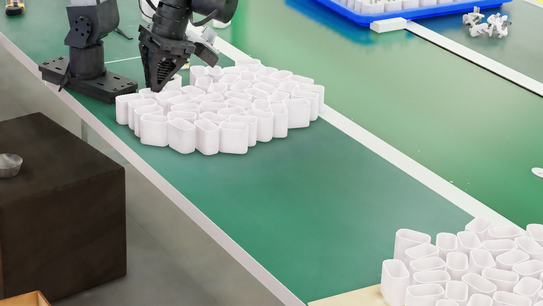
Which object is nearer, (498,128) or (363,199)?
(363,199)

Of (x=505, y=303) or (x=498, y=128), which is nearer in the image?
(x=505, y=303)

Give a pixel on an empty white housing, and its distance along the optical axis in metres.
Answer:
(203, 133), 1.821 metres

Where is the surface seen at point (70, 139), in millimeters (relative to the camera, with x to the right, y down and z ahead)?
(-514, -35, 2916)

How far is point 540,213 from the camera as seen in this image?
1712 mm

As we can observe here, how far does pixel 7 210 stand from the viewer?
2599mm

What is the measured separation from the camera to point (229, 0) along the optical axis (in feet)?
6.153

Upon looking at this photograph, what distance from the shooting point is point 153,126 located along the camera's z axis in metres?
1.843

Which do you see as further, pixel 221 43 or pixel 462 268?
pixel 221 43

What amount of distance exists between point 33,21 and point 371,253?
3.660 feet

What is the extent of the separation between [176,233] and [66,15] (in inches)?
34.62

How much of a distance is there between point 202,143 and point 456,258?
511 millimetres

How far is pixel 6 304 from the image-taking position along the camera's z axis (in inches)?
82.71

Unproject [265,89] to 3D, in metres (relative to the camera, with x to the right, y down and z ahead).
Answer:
(-0.010, -0.111, 2.011)

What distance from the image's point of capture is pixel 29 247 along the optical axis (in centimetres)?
267.7

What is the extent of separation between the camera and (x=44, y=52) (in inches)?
87.67

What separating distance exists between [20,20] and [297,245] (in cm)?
106.5

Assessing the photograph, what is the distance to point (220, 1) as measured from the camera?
6.114 feet
